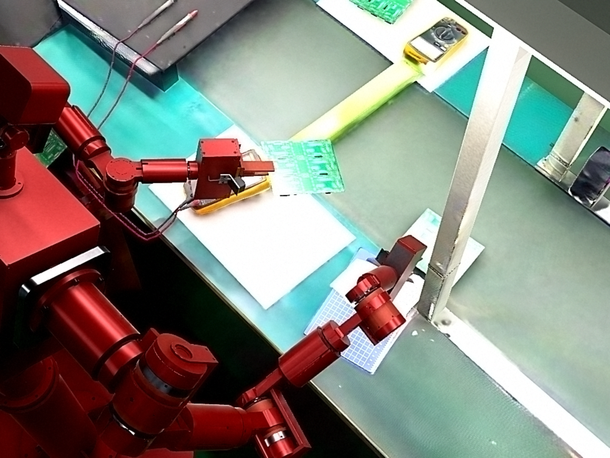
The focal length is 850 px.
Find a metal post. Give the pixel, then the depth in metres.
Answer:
(448, 252), 1.486 metres

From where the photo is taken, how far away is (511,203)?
6.186 feet

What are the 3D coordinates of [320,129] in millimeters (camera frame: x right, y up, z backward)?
(36, 225, -1914)

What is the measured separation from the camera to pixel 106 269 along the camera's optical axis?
4.306 feet

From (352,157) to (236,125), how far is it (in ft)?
0.916

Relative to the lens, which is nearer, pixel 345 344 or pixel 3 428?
pixel 345 344

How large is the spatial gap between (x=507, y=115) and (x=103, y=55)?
118.6cm

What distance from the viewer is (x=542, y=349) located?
5.640ft

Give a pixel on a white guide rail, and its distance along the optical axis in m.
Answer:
(577, 430), 1.630 m

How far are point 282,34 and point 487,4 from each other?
4.274ft

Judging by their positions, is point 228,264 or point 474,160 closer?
point 474,160

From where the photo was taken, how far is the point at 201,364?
1208mm

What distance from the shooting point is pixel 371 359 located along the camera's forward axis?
1.686 m

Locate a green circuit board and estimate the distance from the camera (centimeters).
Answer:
[293, 175], 168.3 centimeters

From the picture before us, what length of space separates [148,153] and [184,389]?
0.854 metres

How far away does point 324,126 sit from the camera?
1918 millimetres

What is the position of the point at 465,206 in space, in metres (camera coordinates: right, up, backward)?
(0.255, 0.036, -1.347)

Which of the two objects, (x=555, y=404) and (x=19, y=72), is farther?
(x=555, y=404)

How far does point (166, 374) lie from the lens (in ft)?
3.816

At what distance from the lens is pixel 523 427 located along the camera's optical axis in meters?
1.630
